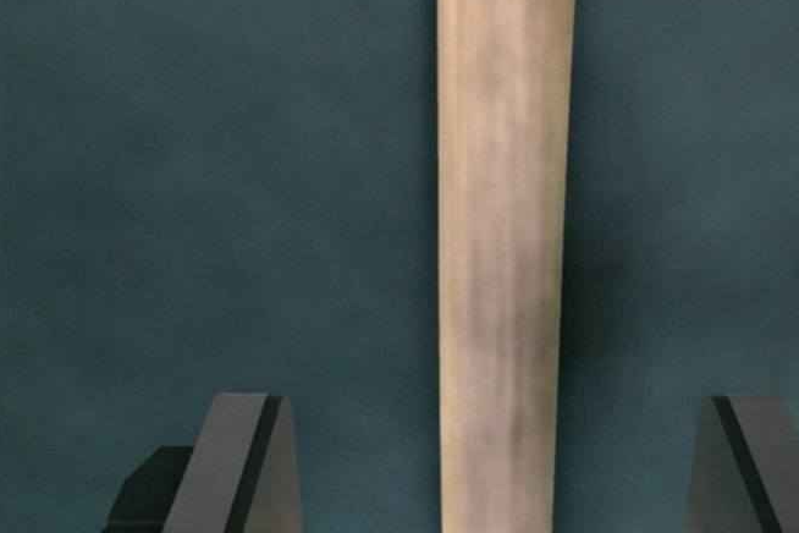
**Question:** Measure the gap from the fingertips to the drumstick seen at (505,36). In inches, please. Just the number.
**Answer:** 1.8

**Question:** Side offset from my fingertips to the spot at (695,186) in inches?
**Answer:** 1.0 right

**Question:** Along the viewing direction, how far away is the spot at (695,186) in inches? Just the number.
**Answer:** 5.2

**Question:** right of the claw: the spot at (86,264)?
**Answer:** no

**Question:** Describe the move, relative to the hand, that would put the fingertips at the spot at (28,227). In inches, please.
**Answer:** 2.3 left, then 0.4 up, then 1.5 forward

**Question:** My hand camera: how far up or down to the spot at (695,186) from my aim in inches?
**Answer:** 0.7 up

